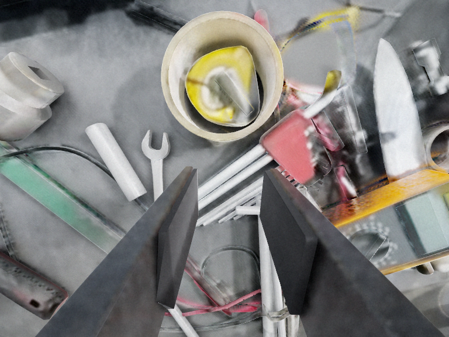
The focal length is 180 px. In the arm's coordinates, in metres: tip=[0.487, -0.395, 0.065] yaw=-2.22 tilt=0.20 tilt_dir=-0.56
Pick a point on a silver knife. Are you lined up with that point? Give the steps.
Silver knife: at (394, 142)
Going straight down, the gripper lands at: (229, 173)
Gap right in the picture ≈ 0.154 m
Gap up in the picture ≈ 0.032 m
Picture right, in the arm's axes = (cos(yaw), sin(yaw)) = (cos(-2.22), sin(-2.22)) = (-0.605, -0.797)
Picture up, in the arm's axes = (-sin(yaw), cos(yaw)) = (0.797, -0.605)
Move = gap right * picture right + gap up * picture up = 0.154 * (-0.605, -0.797) + 0.032 * (0.797, -0.605) = (-0.068, -0.142) m
Target = tip + move = (0.487, -0.395) + (-0.068, -0.142) = (0.419, -0.537) m
Distance to move = sqrt((-0.068)^2 + (-0.142)^2) = 0.157 m
Lined up (within 0.02 m)? 0.157 >= 0.02, so no
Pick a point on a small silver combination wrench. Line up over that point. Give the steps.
Small silver combination wrench: at (156, 172)
Going straight down, the gripper lands at: (229, 173)
Gap right in the picture ≈ -0.075 m
Gap up in the picture ≈ -0.003 m
Picture right, in the arm's axes = (cos(yaw), sin(yaw)) = (cos(-2.22), sin(-2.22)) = (-0.605, -0.797)
Picture up, in the arm's axes = (-sin(yaw), cos(yaw)) = (0.797, -0.605)
Move = gap right * picture right + gap up * picture up = -0.075 * (-0.605, -0.797) + (-0.003) * (0.797, -0.605) = (0.043, 0.062) m
Target = tip + move = (0.487, -0.395) + (0.043, 0.062) = (0.530, -0.333) m
Distance to move = sqrt(0.043^2 + 0.062^2) = 0.075 m
Lined up already (within 0.02 m)? 0.075 >= 0.02, so no
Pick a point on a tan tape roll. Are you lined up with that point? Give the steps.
Tan tape roll: at (230, 31)
Going straight down, the gripper lands at: (229, 173)
Gap right in the picture ≈ -0.002 m
Gap up in the picture ≈ 0.114 m
Picture right, in the arm's axes = (cos(yaw), sin(yaw)) = (cos(-2.22), sin(-2.22)) = (-0.605, -0.797)
Picture up, in the arm's axes = (-sin(yaw), cos(yaw)) = (0.797, -0.605)
Move = gap right * picture right + gap up * picture up = -0.002 * (-0.605, -0.797) + 0.114 * (0.797, -0.605) = (0.092, -0.067) m
Target = tip + move = (0.487, -0.395) + (0.092, -0.067) = (0.579, -0.462) m
Distance to move = sqrt(0.092^2 + (-0.067)^2) = 0.114 m
Lined up (within 0.02 m)? 0.114 >= 0.02, so no
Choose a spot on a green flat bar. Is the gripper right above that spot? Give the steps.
Green flat bar: at (44, 189)
Going straight down, the gripper lands at: (229, 173)
Gap right in the picture ≈ -0.193 m
Gap up in the picture ≈ -0.024 m
Picture right, in the arm's axes = (cos(yaw), sin(yaw)) = (cos(-2.22), sin(-2.22)) = (-0.605, -0.797)
Picture up, in the arm's axes = (-sin(yaw), cos(yaw)) = (0.797, -0.605)
Move = gap right * picture right + gap up * picture up = -0.193 * (-0.605, -0.797) + (-0.024) * (0.797, -0.605) = (0.098, 0.168) m
Target = tip + move = (0.487, -0.395) + (0.098, 0.168) = (0.585, -0.227) m
Distance to move = sqrt(0.098^2 + 0.168^2) = 0.194 m
Lined up (within 0.02 m)? 0.194 >= 0.02, so no
